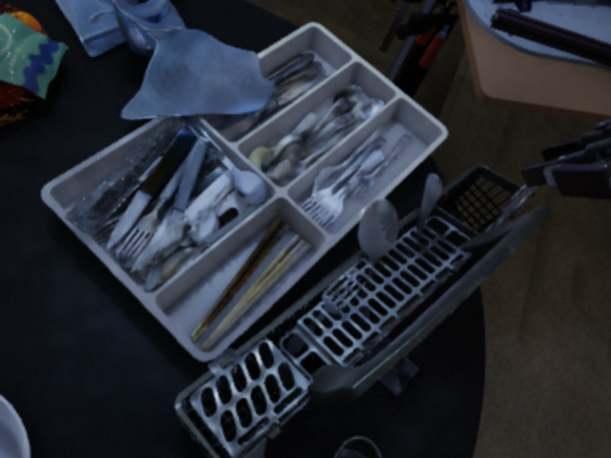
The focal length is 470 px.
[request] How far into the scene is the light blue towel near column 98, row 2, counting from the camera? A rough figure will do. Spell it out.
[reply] Twenty-nine inches.
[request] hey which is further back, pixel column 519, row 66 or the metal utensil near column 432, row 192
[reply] Pixel column 519, row 66.
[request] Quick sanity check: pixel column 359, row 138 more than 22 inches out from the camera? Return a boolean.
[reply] True
